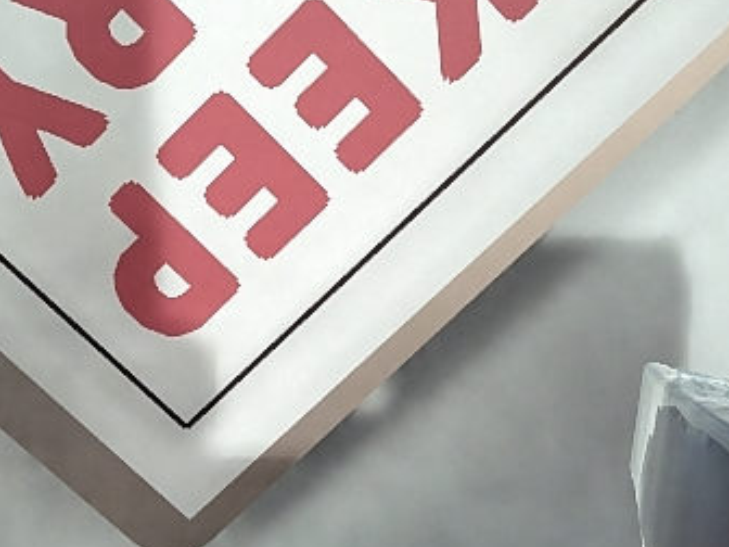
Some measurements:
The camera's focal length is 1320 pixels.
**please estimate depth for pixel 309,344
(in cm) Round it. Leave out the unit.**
13

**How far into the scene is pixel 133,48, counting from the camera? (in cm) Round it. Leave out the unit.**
12

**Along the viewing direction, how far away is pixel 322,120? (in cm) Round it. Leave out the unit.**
12

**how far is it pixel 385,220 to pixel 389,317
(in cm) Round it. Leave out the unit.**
1

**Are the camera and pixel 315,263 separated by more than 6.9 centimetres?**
yep

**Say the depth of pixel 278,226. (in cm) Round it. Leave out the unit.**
13

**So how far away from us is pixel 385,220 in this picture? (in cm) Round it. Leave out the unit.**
13

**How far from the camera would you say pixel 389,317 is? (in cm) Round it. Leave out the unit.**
13

